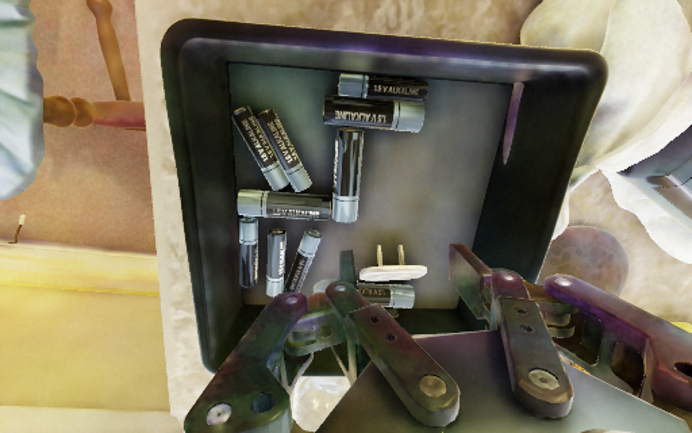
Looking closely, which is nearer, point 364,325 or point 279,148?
point 364,325

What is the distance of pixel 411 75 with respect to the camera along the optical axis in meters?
0.16

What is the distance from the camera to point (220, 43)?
0.390 feet

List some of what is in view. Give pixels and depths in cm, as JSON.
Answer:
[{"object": "socket cap", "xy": [393, 272], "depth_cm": 17.5}, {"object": "black battery", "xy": [349, 137], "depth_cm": 15.7}]

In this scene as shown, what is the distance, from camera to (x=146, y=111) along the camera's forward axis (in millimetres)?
167

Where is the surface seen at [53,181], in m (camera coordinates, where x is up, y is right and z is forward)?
(0.081, -0.688, 0.747)

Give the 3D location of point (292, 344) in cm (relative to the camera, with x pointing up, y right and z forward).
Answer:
(-4.8, -2.0, 11.8)

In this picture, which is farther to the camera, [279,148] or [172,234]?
[172,234]

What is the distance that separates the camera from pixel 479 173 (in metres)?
0.18

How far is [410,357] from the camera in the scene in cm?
8.0

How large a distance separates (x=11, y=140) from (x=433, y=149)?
1.157 feet

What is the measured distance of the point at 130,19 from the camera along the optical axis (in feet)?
2.07

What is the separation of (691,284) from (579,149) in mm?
201

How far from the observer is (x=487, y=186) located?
187 millimetres

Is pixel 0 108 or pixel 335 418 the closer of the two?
pixel 335 418

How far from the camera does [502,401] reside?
74 millimetres

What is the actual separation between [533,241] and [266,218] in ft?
0.47

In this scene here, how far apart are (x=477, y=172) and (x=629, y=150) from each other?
0.07m
